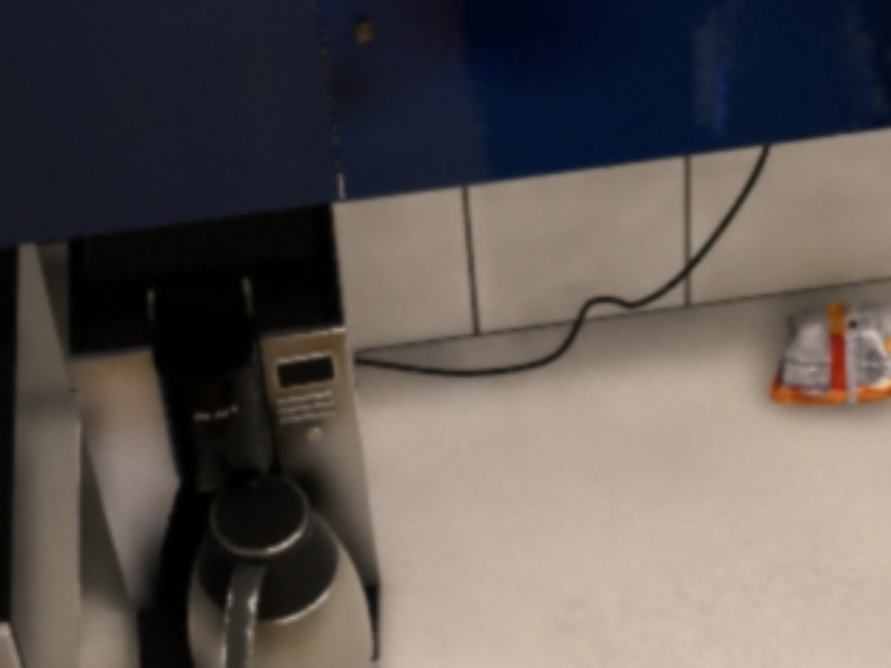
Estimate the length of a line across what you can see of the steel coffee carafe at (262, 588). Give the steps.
Actual size ≈ 14.0 cm
Opposite edges: (192, 588), (362, 588)
Apparent size = 362 - 192 = 170 px
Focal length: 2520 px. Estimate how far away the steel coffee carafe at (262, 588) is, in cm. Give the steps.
Distance = focal length * actual size / apparent size = 2520 * 14.0 / 170 = 207.5 cm
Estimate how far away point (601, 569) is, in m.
2.178
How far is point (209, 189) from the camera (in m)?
1.722
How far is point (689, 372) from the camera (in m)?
2.332
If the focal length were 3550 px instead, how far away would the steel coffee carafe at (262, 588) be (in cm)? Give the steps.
Distance = focal length * actual size / apparent size = 3550 * 14.0 / 170 = 292.4 cm
